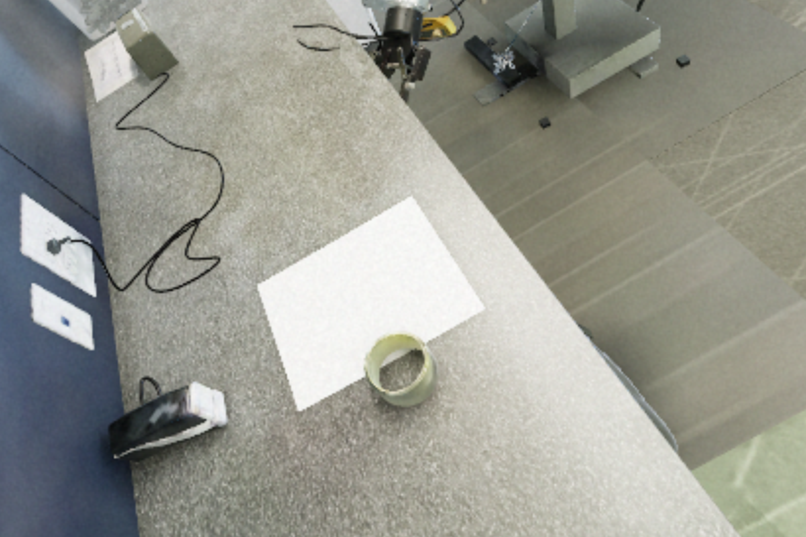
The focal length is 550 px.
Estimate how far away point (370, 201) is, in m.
0.880
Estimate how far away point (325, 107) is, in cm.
103.7
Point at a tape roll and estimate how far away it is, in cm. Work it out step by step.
Location: (425, 386)
Endpoints: (374, 340), (429, 395)
Span in pixels = √((429 - 374)² + (395 - 340)²) = 78 px
True span ≈ 9.4 cm
Distance from the camera = focal length × true span / span in pixels = 550 × 9.4 / 78 = 66.3 cm
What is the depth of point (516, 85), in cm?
204.9
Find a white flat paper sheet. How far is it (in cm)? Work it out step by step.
Location: (352, 274)
Endpoints: (279, 349), (447, 252)
Span in pixels = √((447 - 279)² + (349 - 252)²) = 194 px
True span ≈ 28.0 cm
Distance from the camera = focal length × true span / span in pixels = 550 × 28.0 / 194 = 79.4 cm
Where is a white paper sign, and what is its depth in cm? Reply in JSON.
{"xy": [118, 67], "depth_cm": 139.6}
